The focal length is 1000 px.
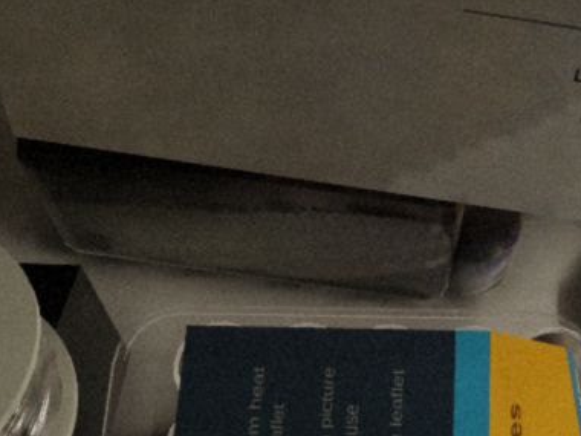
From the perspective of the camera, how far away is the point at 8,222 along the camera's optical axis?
0.244 metres

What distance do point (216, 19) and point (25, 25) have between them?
0.032 metres

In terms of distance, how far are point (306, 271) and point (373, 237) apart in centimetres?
2.5

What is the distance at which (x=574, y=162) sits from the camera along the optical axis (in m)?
0.170

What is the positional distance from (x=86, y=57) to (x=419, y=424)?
0.266 feet

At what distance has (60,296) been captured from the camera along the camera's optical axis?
0.599 feet

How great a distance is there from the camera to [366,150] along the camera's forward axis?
0.577 feet

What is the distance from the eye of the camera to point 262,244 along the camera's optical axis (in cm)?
21.4

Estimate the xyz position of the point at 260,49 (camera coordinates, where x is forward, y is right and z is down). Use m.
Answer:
(0.163, -0.005, -0.027)

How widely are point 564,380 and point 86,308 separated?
9.0cm

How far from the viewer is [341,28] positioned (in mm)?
157

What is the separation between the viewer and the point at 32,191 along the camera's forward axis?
0.248 meters

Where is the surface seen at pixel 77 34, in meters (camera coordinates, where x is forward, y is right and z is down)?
(0.167, -0.034, -0.029)

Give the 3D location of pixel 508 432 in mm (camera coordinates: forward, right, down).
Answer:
(159, 35, 35)

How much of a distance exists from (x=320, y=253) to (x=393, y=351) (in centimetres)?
4.9

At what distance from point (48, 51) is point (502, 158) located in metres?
0.078

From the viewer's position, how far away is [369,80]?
0.164 m

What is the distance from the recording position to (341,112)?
170 millimetres
